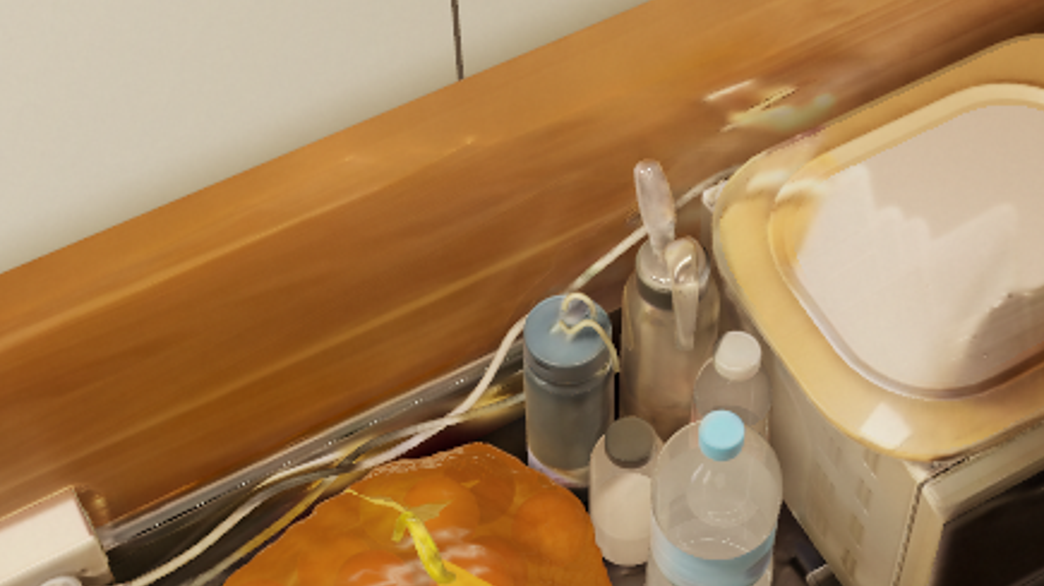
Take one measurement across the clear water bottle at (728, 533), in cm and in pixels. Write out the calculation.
Real span ≈ 8.7 cm
Edges: (650, 529), (774, 536)
Apparent span = √((774 − 650)² + (536 − 529)²) = 124 px
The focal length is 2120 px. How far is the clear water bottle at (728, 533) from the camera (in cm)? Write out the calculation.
Depth = focal length × real span / apparent span = 2120 × 8.7 / 124 = 148.7 cm
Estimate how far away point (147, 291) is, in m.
1.339
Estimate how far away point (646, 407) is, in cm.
159.0
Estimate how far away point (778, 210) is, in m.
1.484
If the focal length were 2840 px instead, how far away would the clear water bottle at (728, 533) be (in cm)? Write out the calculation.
Depth = focal length × real span / apparent span = 2840 × 8.7 / 124 = 199.3 cm
